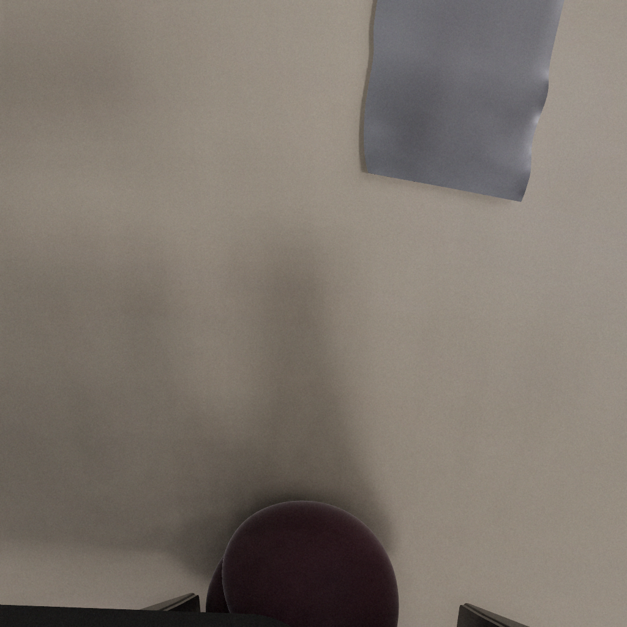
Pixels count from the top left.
<question>What's the distance to the point at (x=149, y=221) from the camera position, in m? Round it. Digits only.</question>
<answer>0.13</answer>
<question>Tell me if the point at (x=142, y=144) is farther away than the point at (x=538, y=417). True or false?</question>
<answer>false</answer>
<question>In this picture, how far from the camera is the point at (x=3, y=180), in m? Round it. Digits only.</question>
<answer>0.13</answer>
<question>Need to know if the point at (x=586, y=231) is further from the camera than the point at (x=90, y=586). True or false?</question>
<answer>false</answer>
<question>what is distance between the point at (x=149, y=221) and the point at (x=3, y=180)
Measure in m. Round it. Digits only.</question>
<answer>0.04</answer>
